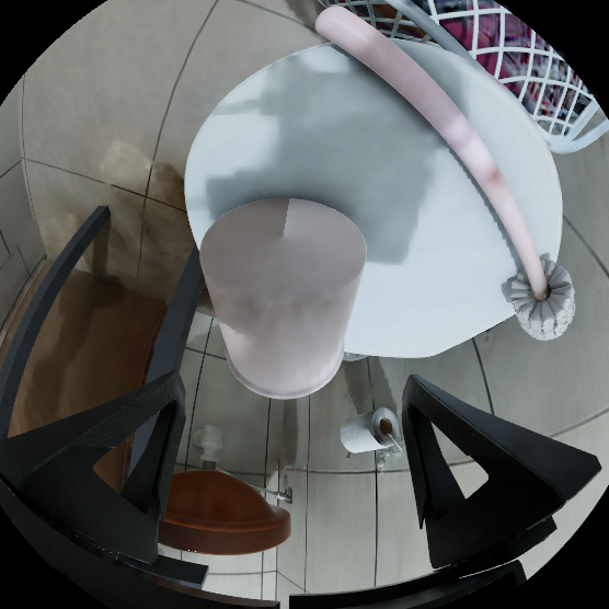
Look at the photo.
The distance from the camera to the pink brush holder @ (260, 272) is 113 millimeters.
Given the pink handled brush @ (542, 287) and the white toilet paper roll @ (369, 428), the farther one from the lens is the white toilet paper roll.
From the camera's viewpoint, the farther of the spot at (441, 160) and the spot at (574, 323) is the spot at (574, 323).
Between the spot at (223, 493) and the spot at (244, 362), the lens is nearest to the spot at (244, 362).
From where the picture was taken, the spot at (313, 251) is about 125 millimeters away.
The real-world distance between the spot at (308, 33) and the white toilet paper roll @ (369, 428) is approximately 798 millimeters.
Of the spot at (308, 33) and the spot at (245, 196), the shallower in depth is the spot at (245, 196).
